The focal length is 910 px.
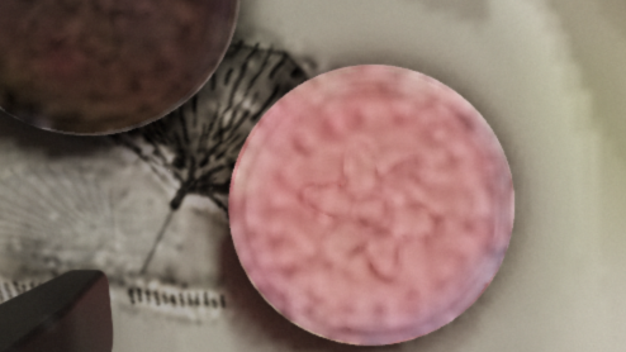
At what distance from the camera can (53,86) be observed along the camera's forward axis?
14.2 cm

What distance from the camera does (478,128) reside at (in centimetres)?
14.1

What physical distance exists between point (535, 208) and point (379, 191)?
2.7cm

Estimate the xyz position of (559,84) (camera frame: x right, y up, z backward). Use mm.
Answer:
(39, 15, -145)

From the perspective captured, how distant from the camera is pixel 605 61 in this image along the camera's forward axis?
141 millimetres

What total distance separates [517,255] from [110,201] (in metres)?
0.068

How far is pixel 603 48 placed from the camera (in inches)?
5.53

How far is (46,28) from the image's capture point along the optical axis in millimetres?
140

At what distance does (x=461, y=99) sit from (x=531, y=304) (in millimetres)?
37

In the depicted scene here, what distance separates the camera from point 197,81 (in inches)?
5.57

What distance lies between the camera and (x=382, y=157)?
0.142 metres

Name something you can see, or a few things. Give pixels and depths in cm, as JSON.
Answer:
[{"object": "pink round disc", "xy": [383, 196], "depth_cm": 14.3}]

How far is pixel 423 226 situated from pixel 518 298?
0.023 m

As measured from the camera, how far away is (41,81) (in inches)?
5.59

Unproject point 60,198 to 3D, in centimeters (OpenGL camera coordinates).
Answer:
(-4.2, -0.4, -15.3)
